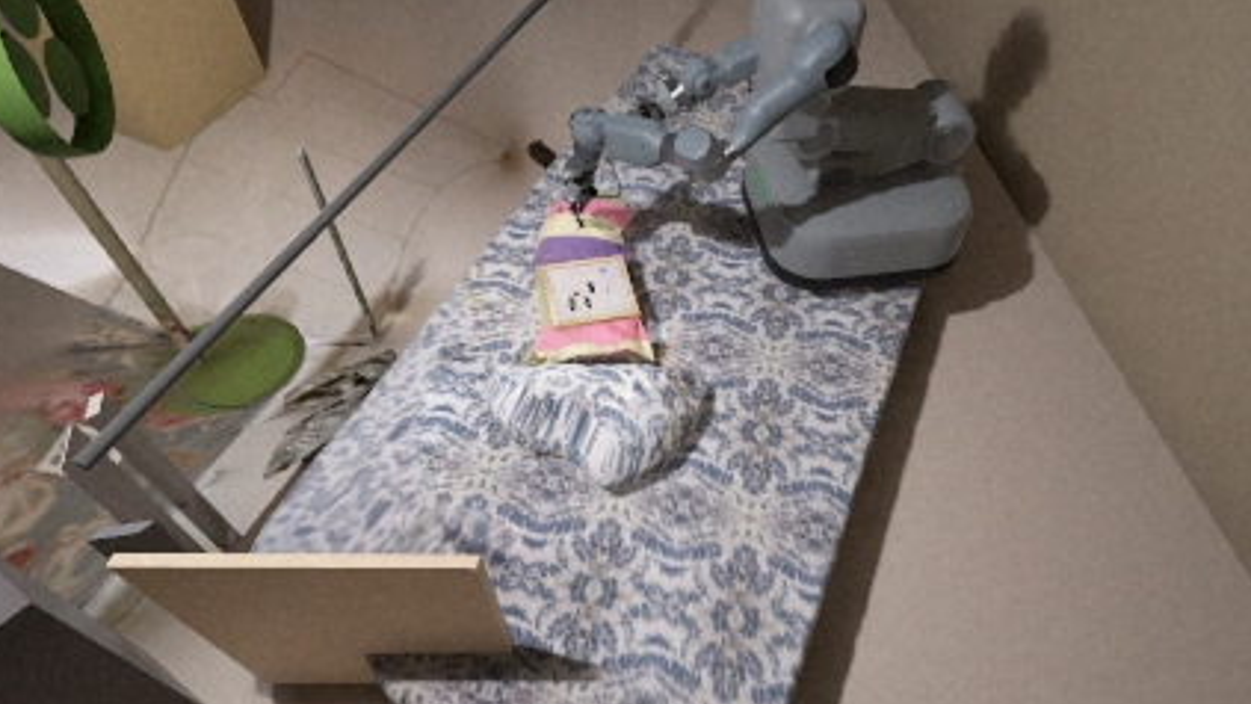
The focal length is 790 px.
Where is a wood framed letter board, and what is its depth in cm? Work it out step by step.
Pixel: (578, 273)
Edge pixels: (547, 298), (632, 285)
Size in pixels = √((632 - 547)² + (298 - 285)²) = 86 px
True size ≈ 23.3 cm
Depth = focal length · true size / size in pixels = 790 · 23.3 / 86 = 214.0 cm
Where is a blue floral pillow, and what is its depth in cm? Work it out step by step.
Pixel: (637, 412)
Edge pixels: (499, 427), (694, 427)
Size in pixels = 694 - 499 = 195 px
True size ≈ 48.6 cm
Depth = focal length · true size / size in pixels = 790 · 48.6 / 195 = 196.9 cm
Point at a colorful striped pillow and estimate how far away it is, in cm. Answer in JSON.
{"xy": [607, 338], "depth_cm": 207.2}
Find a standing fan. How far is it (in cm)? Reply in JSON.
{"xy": [81, 72], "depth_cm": 167.9}
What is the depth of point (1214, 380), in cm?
216.8
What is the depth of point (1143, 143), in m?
2.291
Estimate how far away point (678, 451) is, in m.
1.978
